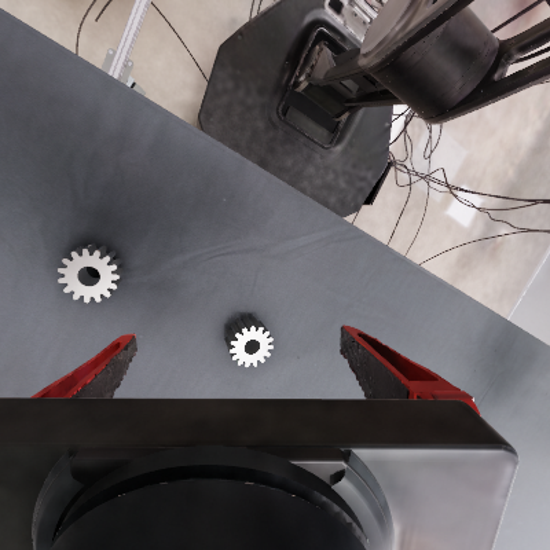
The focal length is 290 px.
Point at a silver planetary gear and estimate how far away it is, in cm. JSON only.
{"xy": [239, 338], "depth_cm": 25.9}
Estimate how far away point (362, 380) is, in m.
0.115
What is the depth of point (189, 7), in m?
0.955
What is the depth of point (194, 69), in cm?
100.1
